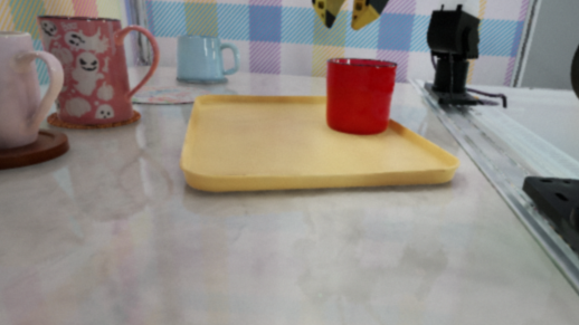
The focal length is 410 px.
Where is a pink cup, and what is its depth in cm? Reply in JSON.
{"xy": [88, 76], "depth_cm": 47.6}
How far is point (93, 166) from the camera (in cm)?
38.7
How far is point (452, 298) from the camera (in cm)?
23.1
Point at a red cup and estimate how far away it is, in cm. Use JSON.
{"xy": [359, 104], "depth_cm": 50.2}
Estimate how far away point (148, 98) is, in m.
0.68
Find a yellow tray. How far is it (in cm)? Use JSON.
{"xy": [273, 130], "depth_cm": 52.2}
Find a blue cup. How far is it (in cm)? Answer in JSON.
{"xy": [208, 66], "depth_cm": 85.7}
